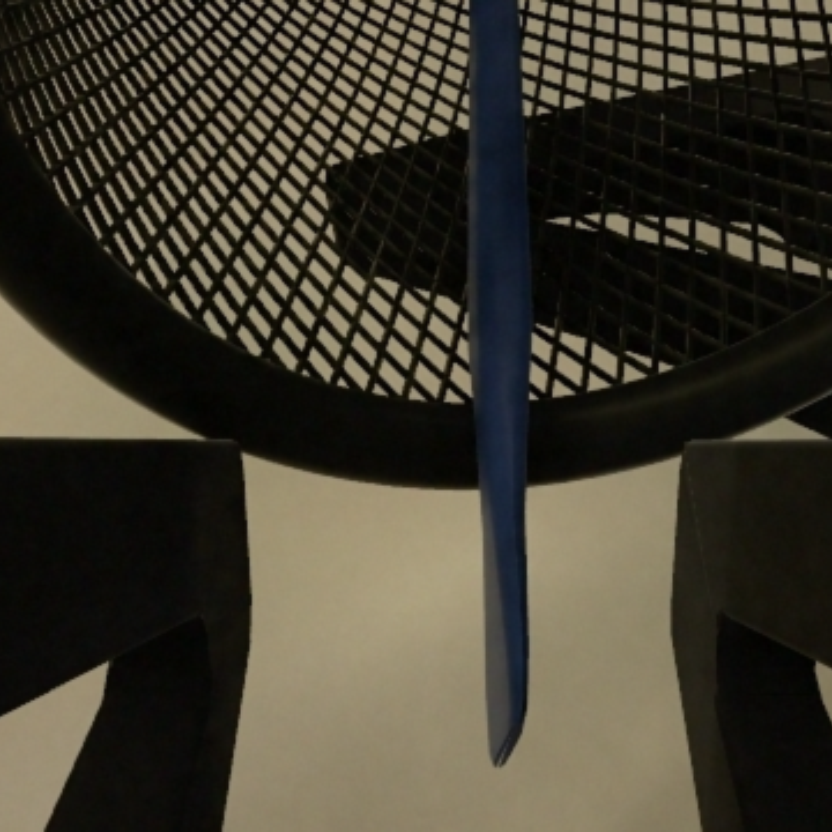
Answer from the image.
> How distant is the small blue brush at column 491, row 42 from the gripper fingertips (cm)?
I estimate 5.3 centimeters.
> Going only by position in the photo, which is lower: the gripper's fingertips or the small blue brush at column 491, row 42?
The gripper's fingertips are lower in the photo.
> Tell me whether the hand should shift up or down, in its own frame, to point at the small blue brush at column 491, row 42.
Go up.
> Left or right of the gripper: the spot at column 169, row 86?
Left for the spot at column 169, row 86.
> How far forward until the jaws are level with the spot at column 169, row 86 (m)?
Roughly 0.043 meters ahead of the tips.
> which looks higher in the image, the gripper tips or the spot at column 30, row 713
The gripper tips are higher in the image.
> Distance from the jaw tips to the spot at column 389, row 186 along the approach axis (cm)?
Close to 4.9 centimeters.
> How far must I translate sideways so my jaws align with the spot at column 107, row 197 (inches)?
1.0 inches left or so.
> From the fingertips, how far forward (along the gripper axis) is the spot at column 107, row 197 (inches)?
0.5 inches more.
